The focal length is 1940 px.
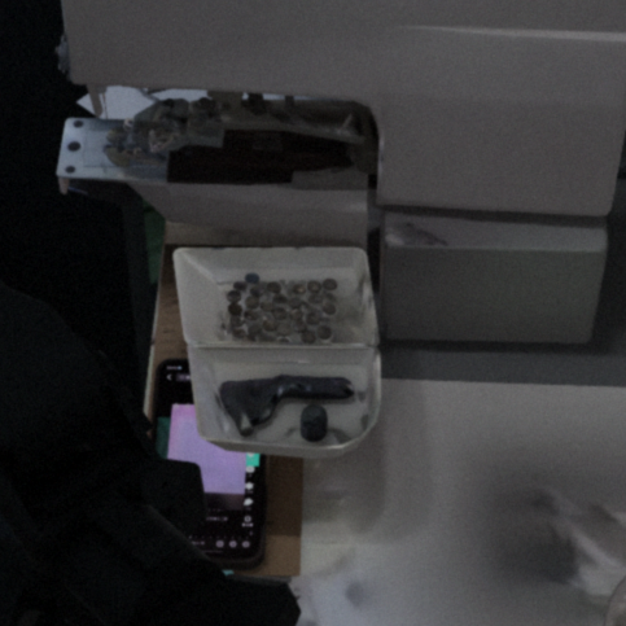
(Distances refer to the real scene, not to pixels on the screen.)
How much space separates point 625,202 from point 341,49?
0.353 meters

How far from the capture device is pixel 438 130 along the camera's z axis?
126.9cm

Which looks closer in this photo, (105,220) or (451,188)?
(451,188)

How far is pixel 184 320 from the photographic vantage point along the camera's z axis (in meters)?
1.296

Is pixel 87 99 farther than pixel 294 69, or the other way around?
pixel 87 99

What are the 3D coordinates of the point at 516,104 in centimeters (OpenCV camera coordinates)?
(13.1, -13.4, 124.5)

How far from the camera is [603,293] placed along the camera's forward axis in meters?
1.431

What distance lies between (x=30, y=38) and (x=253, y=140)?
40.2cm

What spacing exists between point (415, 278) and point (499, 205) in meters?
0.078

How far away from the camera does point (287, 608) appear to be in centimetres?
102.0

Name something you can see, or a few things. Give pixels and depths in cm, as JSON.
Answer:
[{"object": "small dark cylinder", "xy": [309, 427], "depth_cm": 123.9}]

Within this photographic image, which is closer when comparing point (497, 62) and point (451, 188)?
point (497, 62)

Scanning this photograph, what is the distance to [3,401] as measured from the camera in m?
0.905

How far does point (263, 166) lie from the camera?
4.433 ft

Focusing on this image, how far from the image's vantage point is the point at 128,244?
191.8 cm

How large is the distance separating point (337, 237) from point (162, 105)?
153 millimetres

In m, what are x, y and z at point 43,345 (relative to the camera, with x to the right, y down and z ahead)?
(-0.128, 0.015, 0.923)

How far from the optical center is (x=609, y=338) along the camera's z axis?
4.604 ft
